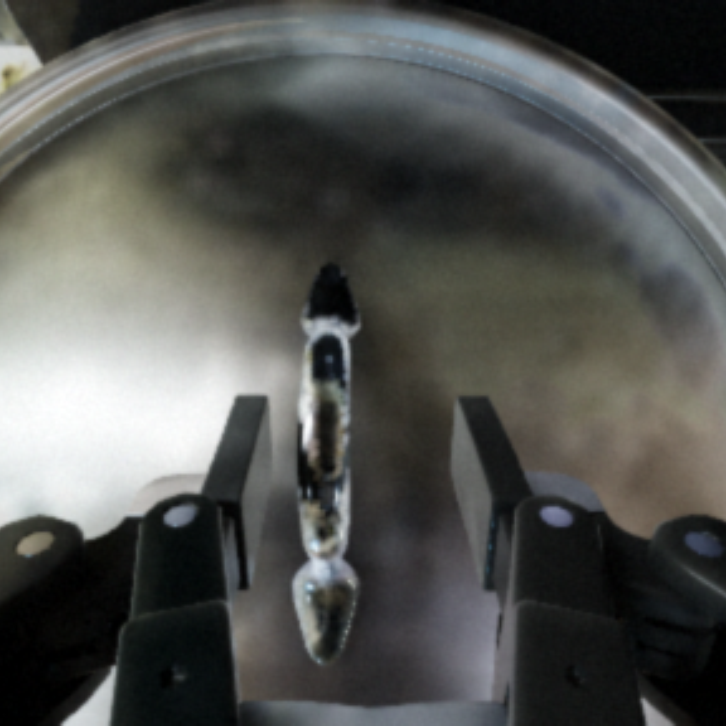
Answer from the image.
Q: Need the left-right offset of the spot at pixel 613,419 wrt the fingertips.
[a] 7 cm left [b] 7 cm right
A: b
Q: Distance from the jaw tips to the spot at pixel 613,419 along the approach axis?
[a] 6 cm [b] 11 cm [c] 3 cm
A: c
